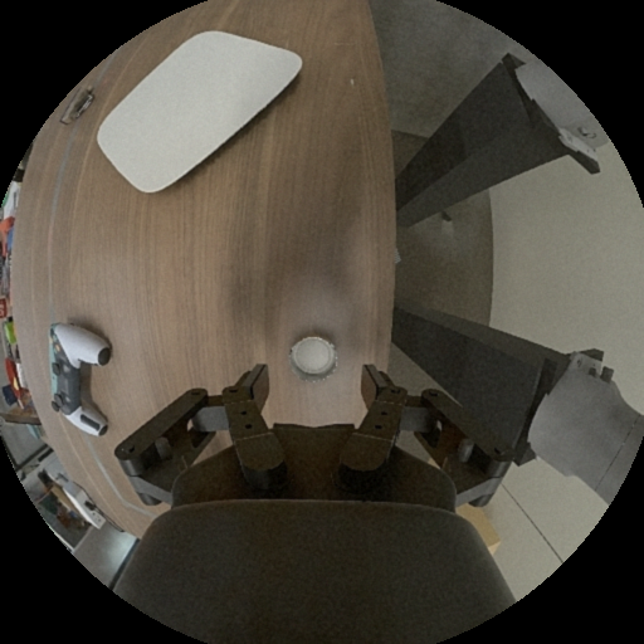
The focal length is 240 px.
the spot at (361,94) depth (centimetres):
15.4
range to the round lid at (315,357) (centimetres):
19.9
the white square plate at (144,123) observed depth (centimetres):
14.2
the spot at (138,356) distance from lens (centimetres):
19.8
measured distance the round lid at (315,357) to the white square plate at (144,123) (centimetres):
32.6
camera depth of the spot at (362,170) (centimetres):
17.1
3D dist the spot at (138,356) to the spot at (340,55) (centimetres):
40.3
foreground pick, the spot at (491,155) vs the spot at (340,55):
spot at (340,55)
